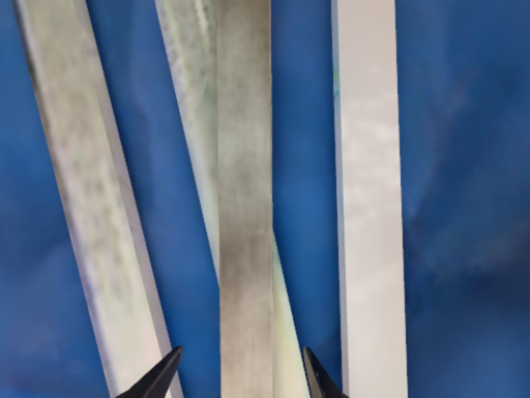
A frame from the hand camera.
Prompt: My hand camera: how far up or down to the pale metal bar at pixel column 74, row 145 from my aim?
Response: 0.127 m up.

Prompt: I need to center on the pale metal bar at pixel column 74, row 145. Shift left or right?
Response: Left.

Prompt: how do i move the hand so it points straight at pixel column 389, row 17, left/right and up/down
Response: 0.109 m to the right, 0.226 m up.

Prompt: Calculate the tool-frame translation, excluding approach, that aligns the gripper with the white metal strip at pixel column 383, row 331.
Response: 0.102 m to the right, 0.014 m down.

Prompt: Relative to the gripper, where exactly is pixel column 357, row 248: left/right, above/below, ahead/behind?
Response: 0.082 m to the right, 0.049 m up, 0.028 m forward.

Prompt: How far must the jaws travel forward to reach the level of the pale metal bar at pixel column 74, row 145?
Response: 0.033 m.

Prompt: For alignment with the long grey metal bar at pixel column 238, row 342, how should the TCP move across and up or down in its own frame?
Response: 0.006 m to the left, 0.015 m down.

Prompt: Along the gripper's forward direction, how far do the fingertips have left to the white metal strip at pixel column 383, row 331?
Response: 0.030 m.

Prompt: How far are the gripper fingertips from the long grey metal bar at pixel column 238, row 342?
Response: 0.027 m.

